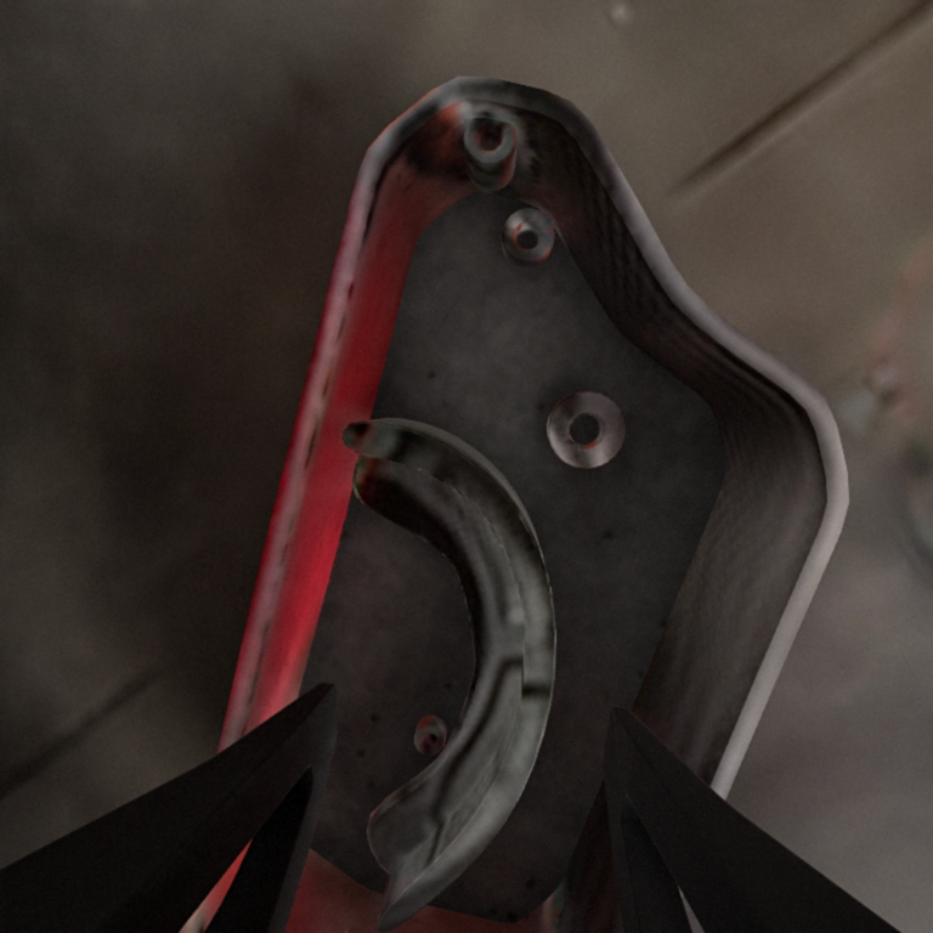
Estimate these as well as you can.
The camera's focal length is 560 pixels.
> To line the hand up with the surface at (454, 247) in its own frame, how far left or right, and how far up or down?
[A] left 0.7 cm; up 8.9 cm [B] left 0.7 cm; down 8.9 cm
A
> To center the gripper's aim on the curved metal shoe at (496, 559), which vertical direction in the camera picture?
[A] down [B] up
B
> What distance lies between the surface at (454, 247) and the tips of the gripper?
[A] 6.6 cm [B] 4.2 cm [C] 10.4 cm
C
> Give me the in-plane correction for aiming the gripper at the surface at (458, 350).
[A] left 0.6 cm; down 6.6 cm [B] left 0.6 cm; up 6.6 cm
B
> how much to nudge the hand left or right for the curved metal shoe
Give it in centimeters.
Right 0.4 cm
